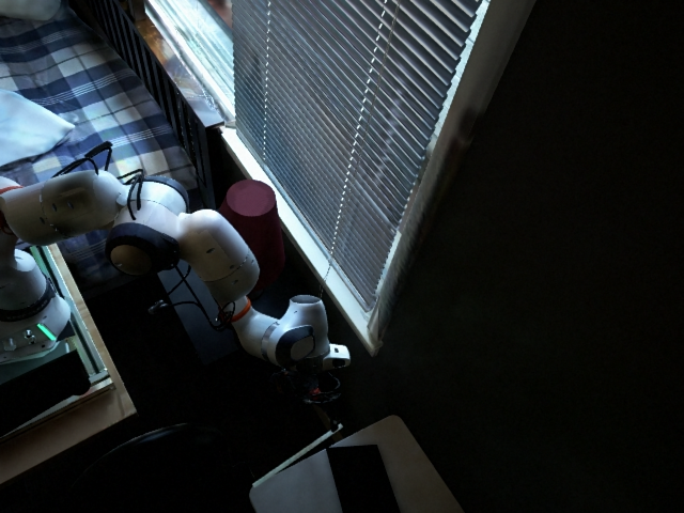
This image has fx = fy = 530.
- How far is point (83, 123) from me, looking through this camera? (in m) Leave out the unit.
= 1.80
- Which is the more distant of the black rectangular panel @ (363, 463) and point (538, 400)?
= black rectangular panel @ (363, 463)
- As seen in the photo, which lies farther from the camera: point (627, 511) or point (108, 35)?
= point (108, 35)
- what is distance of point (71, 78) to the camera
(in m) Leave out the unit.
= 1.91
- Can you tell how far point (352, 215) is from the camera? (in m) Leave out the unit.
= 1.19
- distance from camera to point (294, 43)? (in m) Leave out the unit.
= 1.11
